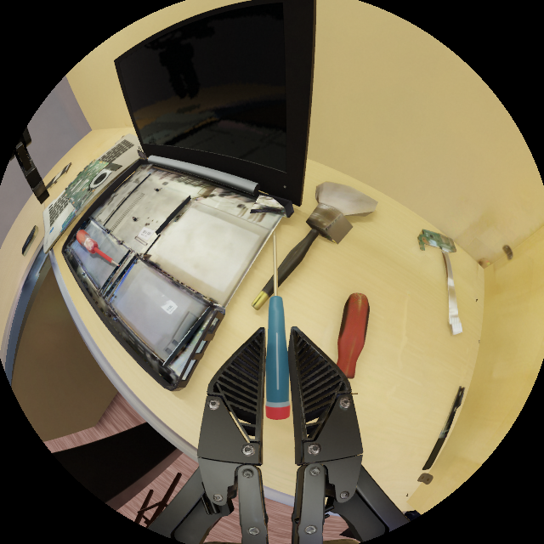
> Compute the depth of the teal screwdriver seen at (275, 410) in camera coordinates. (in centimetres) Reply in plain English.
9.6 cm, roughly.
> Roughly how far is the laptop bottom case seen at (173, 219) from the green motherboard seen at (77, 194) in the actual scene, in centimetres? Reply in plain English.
34.8 cm
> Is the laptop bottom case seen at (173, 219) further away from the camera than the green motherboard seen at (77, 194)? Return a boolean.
false
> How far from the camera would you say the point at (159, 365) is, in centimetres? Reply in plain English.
Close to 15.7 cm.
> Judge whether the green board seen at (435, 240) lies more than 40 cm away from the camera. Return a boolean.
false
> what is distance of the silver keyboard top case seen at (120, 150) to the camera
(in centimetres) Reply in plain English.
It's roughly 33.6 cm from the lens.
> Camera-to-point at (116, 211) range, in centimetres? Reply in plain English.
Roughly 25.2 cm.
